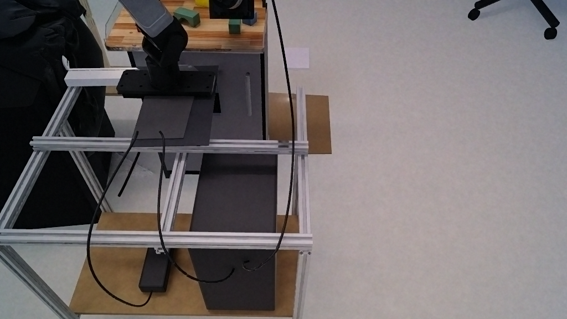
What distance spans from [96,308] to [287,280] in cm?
44.8

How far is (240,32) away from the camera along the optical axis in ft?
3.479

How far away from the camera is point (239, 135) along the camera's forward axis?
4.195 ft

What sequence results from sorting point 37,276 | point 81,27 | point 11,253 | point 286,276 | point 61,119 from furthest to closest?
1. point 81,27
2. point 286,276
3. point 61,119
4. point 37,276
5. point 11,253

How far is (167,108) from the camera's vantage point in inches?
33.73

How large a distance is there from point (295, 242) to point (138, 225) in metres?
0.602

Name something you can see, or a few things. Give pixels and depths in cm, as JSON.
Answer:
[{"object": "green arch", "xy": [180, 14], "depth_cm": 107.1}]

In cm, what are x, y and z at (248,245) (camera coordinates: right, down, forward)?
(-5.7, 13.9, 67.8)

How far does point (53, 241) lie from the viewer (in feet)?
2.212

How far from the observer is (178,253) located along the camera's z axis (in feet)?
3.489

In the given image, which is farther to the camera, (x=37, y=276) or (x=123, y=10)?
(x=123, y=10)

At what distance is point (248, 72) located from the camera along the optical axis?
1.096 metres

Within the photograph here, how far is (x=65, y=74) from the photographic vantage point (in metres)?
1.076

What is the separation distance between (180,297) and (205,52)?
0.600 m

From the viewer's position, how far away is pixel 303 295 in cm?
82.6

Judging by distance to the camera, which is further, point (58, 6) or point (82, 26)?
point (82, 26)

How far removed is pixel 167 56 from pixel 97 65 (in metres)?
0.660

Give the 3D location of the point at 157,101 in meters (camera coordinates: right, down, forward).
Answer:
(-0.263, -0.121, 0.871)
